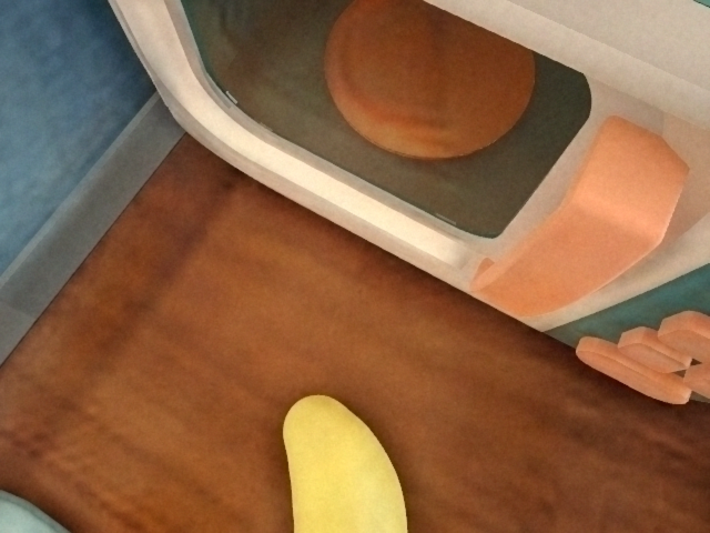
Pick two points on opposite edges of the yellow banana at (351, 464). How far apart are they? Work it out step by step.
Real size ≈ 3.3 cm
Edges: (289, 472), (390, 460)
Size in the image = sqrt((390 - 289)^2 + (472 - 460)^2) = 102 px
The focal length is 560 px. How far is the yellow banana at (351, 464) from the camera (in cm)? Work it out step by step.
Distance from the camera = focal length * real size / size in the image = 560 * 3.3 / 102 = 18.1 cm
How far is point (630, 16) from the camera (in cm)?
8.2
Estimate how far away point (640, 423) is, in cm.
20.7
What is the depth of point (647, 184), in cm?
9.9
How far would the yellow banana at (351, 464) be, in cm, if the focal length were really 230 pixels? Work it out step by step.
Distance from the camera = focal length * real size / size in the image = 230 * 3.3 / 102 = 7.4 cm
